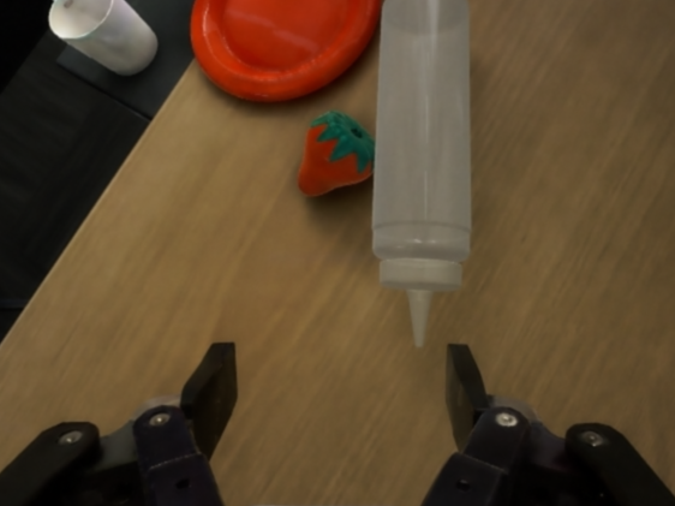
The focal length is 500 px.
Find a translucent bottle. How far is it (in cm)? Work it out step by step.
Location: (412, 108)
Edges: (375, 120), (469, 123)
Size in the image = √((469 − 375)² + (123 − 120)²) = 94 px
Physical size ≈ 4.9 cm
Depth = focal length × physical size ÷ size in the image = 500 × 4.9 ÷ 94 = 26.1 cm
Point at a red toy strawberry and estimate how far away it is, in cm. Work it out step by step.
Location: (327, 167)
Edges: (335, 187), (339, 111)
Size in the image = √((339 − 335)² + (187 − 111)²) = 76 px
Physical size ≈ 4.2 cm
Depth = focal length × physical size ÷ size in the image = 500 × 4.2 ÷ 76 = 27.6 cm
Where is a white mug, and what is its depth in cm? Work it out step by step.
Location: (120, 33)
Edges: (79, 51), (128, 4)
Size in the image = √((128 − 79)² + (51 − 4)²) = 68 px
Physical size ≈ 7.1 cm
Depth = focal length × physical size ÷ size in the image = 500 × 7.1 ÷ 68 = 52.2 cm
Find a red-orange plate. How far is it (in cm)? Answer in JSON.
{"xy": [274, 29], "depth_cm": 34.2}
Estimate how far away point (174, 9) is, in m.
0.60
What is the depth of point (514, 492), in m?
0.12
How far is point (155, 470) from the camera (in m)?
0.10
